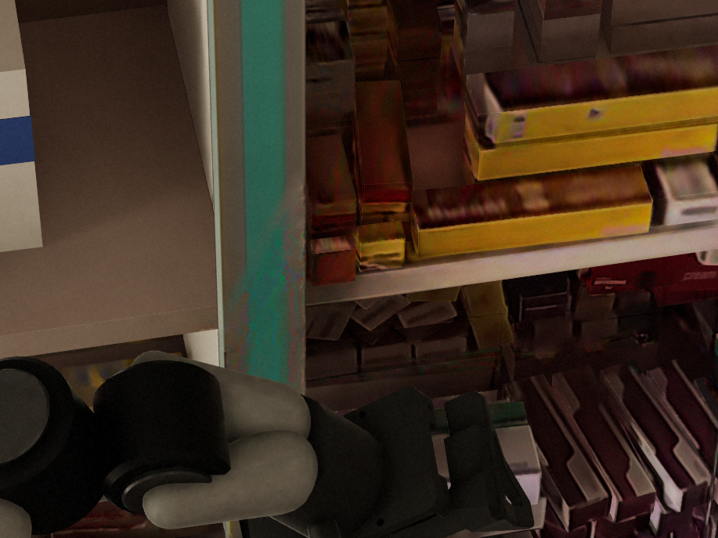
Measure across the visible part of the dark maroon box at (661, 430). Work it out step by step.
Physical span ≈ 3.0 cm
Edges: (637, 447), (675, 422)
Span in pixels = √((675 - 637)² + (447 - 422)²) = 45 px
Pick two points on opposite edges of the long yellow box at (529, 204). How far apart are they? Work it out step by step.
Physical span ≈ 3.8 cm
Edges: (527, 177), (534, 245)
Span in pixels = √((534 - 527)² + (245 - 177)²) = 68 px
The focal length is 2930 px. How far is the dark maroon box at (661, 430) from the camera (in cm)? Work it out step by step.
Depth = focal length × physical span / span in pixels = 2930 × 3.0 / 45 = 195.3 cm
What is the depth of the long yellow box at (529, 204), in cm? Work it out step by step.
Depth = focal length × physical span / span in pixels = 2930 × 3.8 / 68 = 163.7 cm
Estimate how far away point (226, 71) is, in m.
1.447
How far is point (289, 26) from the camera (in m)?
1.433
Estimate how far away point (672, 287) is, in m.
1.902
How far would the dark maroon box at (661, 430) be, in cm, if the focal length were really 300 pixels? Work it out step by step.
Depth = focal length × physical span / span in pixels = 300 × 3.0 / 45 = 20.0 cm
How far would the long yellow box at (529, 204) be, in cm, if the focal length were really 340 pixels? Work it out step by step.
Depth = focal length × physical span / span in pixels = 340 × 3.8 / 68 = 19.0 cm
